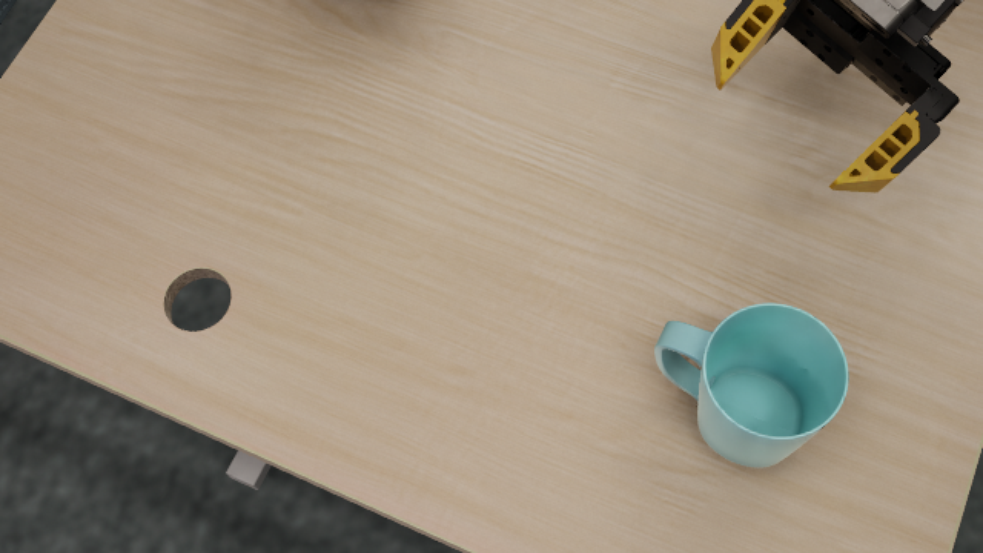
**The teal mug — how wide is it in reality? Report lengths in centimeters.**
About 9.7 centimetres.

